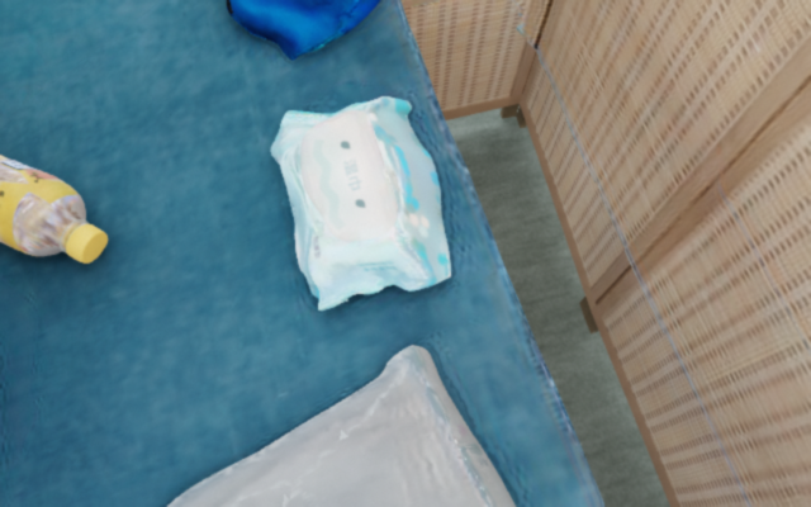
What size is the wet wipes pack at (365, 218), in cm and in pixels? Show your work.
Real size ≈ 16.0 cm
Endpoints: (342, 109), (381, 288)
Apparent size = √((381 - 342)² + (288 - 109)²) = 183 px
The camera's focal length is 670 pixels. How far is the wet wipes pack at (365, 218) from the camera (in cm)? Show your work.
Depth = focal length × real size / apparent size = 670 × 16.0 / 183 = 58.6 cm
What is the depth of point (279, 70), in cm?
68.5
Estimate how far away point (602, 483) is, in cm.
120.3
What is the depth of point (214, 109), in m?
0.66
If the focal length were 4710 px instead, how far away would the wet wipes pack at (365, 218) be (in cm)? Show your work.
Depth = focal length × real size / apparent size = 4710 × 16.0 / 183 = 411.8 cm
